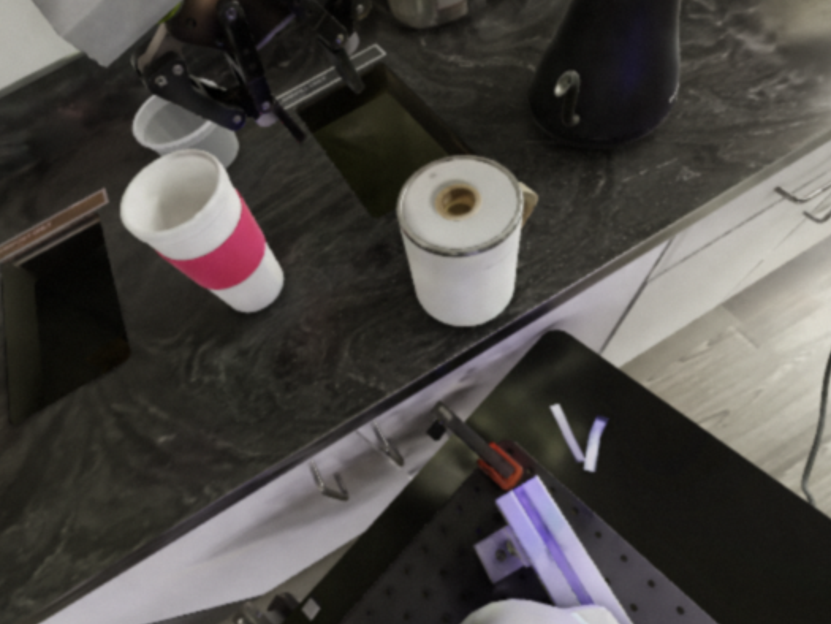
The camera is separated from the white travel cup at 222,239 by thirty-eight centimetres.
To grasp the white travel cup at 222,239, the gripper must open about eight centimetres.
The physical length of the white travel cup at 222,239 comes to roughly seventeen centimetres.
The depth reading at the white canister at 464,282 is thirty-five centimetres.
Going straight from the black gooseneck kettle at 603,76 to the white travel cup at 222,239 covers thirty-eight centimetres.
